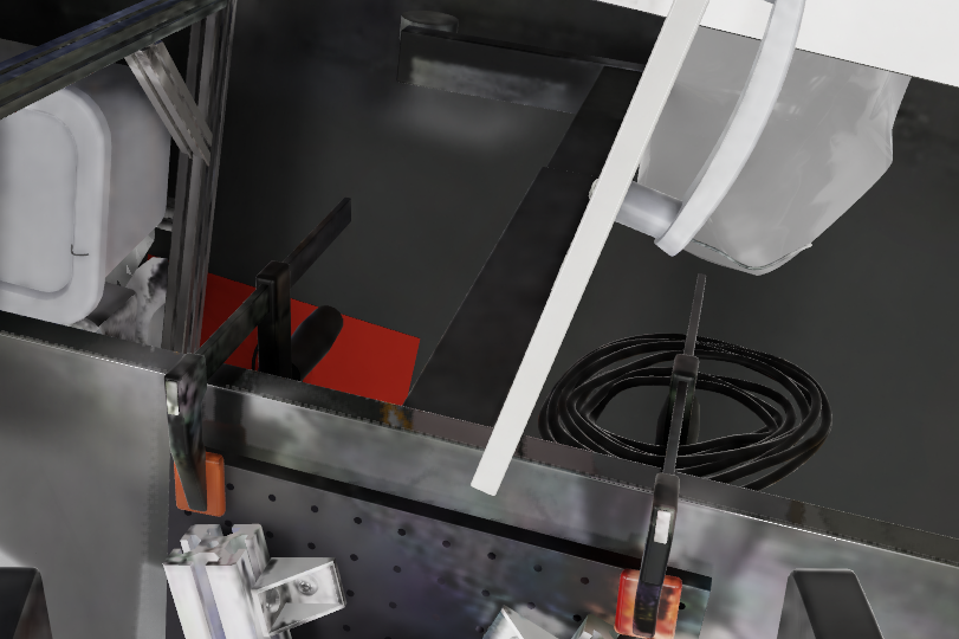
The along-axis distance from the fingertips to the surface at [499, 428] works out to 21.0 centimeters.
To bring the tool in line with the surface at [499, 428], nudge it right.
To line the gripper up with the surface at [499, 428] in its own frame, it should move 3.1 centimeters to the right and 12.7 centimeters down.
